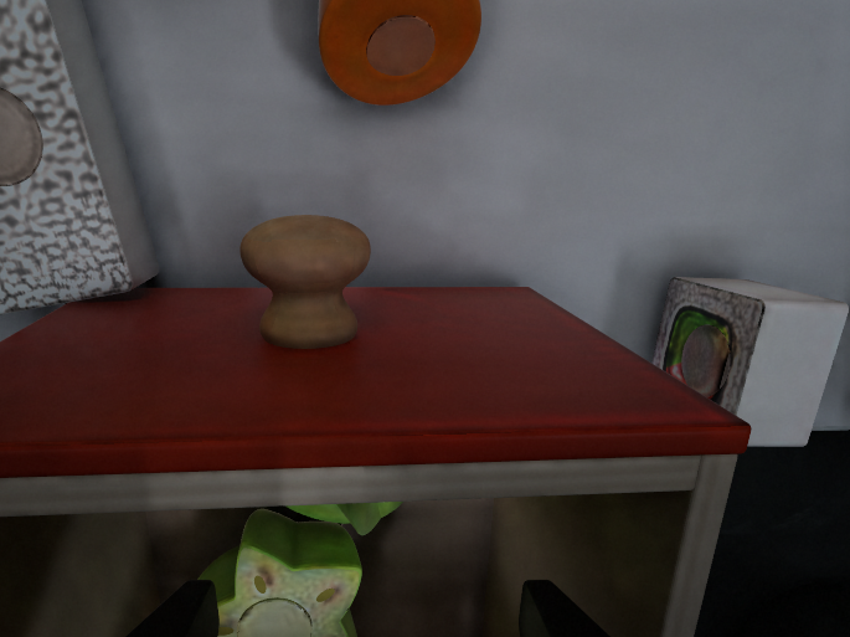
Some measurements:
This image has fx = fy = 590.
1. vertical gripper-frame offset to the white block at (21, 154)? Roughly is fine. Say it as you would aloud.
up by seven centimetres
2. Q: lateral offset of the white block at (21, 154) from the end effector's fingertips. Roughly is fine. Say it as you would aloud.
left by seven centimetres
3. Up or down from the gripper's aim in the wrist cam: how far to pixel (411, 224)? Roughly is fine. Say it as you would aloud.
up by five centimetres
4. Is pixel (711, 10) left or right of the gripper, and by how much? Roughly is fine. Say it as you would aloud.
right by eight centimetres
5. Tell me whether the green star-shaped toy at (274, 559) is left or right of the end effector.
left
